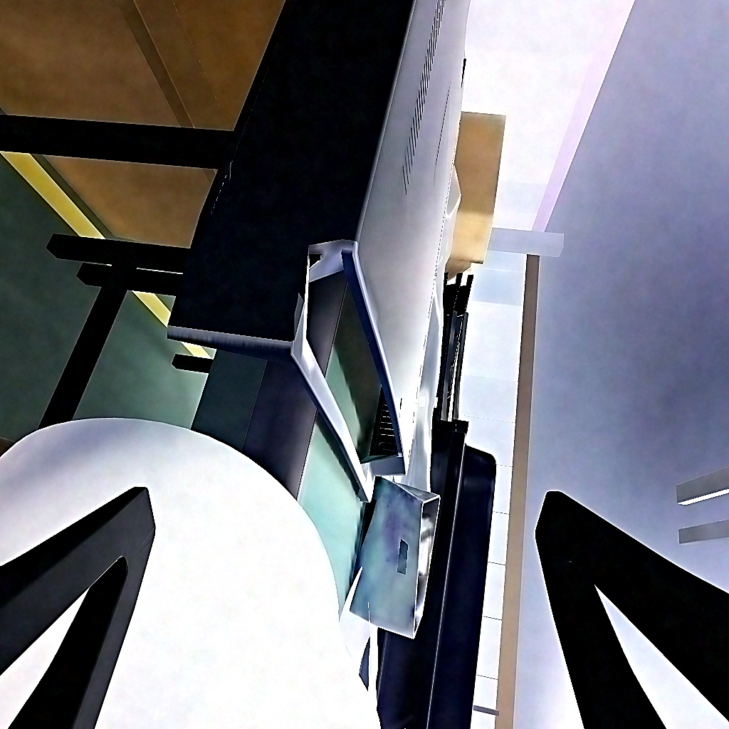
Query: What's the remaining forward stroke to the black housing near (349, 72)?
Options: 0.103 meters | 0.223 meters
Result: 0.103 meters
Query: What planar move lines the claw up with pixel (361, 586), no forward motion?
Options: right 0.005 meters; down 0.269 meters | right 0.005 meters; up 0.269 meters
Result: right 0.005 meters; down 0.269 meters
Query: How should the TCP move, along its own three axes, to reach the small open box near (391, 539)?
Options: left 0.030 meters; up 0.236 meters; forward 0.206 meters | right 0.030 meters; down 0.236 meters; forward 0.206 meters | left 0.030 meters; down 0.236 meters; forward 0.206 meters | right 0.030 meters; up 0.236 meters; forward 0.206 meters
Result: right 0.030 meters; down 0.236 meters; forward 0.206 meters
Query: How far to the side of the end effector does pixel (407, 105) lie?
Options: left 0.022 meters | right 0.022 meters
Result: right 0.022 meters
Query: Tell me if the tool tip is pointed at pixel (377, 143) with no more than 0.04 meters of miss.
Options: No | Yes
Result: No
